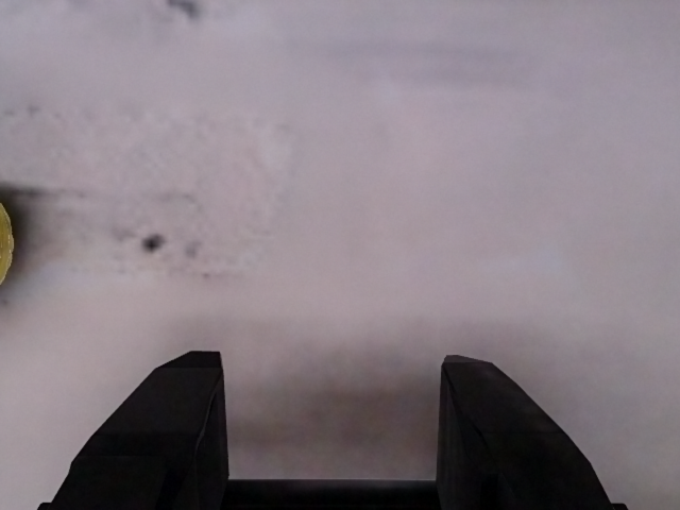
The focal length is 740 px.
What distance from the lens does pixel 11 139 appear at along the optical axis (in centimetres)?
16.0

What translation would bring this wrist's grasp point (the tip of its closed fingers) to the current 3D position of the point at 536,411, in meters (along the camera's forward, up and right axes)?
(-0.025, 0.006, 0.032)

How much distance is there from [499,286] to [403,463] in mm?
53

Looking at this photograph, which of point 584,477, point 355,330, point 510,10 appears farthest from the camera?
point 355,330

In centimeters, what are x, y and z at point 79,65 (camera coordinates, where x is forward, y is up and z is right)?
(15.5, 4.0, -5.5)

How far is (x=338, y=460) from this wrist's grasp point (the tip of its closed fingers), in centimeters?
5.3

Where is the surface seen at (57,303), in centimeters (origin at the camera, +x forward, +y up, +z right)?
(17.3, -1.1, -6.6)

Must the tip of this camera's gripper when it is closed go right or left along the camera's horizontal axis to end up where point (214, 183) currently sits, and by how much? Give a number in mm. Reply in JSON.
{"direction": "left", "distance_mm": 27}

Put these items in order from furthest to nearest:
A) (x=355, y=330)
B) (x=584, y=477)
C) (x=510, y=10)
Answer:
(x=355, y=330) → (x=510, y=10) → (x=584, y=477)

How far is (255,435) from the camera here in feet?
0.607

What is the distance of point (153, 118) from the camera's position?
0.159 meters

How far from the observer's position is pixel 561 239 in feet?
0.557

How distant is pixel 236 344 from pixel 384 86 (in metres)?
0.069

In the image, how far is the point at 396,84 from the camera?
158 millimetres

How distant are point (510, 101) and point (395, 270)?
0.045 m

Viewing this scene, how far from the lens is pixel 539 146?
163 mm

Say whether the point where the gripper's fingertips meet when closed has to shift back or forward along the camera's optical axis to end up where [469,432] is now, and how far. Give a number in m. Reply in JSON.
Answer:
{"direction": "back", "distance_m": 0.029}

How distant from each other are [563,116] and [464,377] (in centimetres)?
6.7

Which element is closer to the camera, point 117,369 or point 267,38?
point 267,38

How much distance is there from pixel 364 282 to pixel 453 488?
0.208ft

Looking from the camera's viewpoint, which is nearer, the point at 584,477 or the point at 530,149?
the point at 584,477

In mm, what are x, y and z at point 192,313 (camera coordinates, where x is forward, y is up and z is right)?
(174, -14, -35)

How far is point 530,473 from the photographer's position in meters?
0.100

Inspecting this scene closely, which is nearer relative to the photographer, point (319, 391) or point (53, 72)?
point (53, 72)

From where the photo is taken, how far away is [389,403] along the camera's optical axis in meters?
0.183

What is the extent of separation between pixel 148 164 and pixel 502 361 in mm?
95

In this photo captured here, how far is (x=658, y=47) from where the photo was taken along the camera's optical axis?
0.513 feet
